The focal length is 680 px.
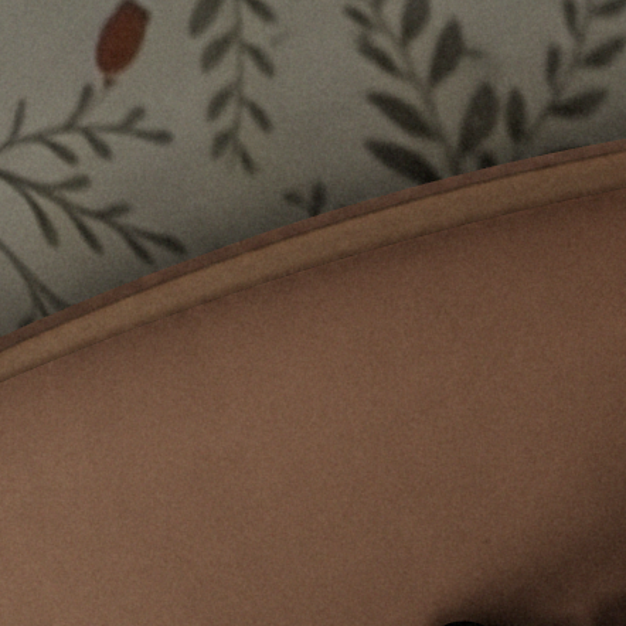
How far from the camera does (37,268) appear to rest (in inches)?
3.66

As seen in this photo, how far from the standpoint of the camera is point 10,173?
89mm

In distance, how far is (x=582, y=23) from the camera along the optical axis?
0.229 feet

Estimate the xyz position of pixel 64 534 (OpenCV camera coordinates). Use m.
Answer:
(-0.043, 0.035, 0.106)

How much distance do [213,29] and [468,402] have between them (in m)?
0.057

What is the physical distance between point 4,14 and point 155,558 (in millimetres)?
85

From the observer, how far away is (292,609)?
0.103 m

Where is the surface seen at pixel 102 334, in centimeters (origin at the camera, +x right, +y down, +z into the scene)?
(-1.4, 0.1, 4.5)

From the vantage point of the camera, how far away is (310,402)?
89 millimetres

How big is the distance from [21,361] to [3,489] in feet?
0.231

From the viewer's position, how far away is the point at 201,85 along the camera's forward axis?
81 mm

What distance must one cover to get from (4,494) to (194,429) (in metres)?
0.040

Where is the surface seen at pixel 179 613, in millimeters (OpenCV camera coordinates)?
(-25, 51, 108)

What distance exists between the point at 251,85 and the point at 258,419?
4.4cm

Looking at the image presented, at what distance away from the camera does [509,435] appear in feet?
0.281

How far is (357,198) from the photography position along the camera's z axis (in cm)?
8.2

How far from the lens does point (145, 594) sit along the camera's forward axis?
0.353 feet

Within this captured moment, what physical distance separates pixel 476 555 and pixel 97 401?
61 mm
